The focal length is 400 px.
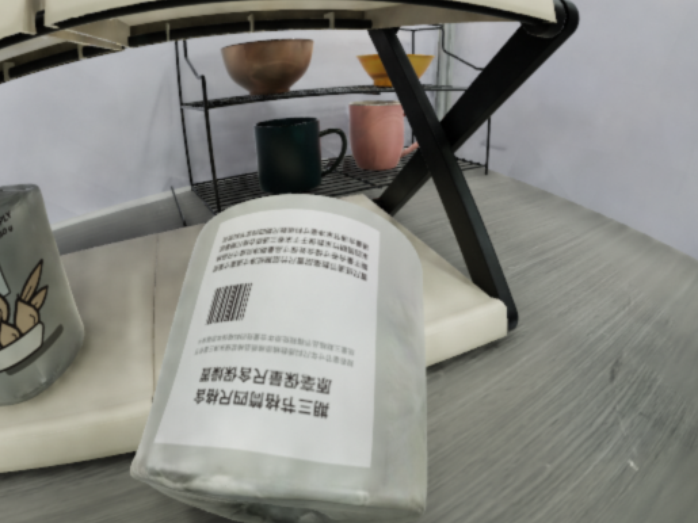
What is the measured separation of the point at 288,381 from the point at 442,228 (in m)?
0.368

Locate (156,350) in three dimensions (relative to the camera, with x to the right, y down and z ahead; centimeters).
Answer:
(-12.4, 5.6, 23.5)

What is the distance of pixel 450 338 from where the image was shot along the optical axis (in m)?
0.246

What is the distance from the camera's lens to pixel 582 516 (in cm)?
14.9

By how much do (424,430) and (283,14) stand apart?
14.54 inches

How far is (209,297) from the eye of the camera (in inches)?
5.20

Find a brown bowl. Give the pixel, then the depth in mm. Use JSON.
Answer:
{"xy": [292, 54], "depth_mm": 450}

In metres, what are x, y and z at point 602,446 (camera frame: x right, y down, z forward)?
(0.145, 0.108, 0.185)

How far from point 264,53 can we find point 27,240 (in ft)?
1.166

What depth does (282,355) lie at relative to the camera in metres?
0.111

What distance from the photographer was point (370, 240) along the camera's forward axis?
0.149 meters

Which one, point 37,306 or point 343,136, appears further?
point 343,136

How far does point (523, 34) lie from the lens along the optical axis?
20.6 centimetres

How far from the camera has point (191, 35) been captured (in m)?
0.299

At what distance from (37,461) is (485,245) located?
327mm

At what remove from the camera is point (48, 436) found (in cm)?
16.6

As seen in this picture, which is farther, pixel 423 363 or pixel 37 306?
pixel 37 306

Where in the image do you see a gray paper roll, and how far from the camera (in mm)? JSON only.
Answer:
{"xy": [274, 438], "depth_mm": 96}

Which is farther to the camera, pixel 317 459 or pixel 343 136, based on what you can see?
pixel 343 136

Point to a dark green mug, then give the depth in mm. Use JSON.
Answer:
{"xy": [281, 161], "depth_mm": 482}

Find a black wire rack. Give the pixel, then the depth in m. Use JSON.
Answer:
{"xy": [205, 103], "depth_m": 0.373}
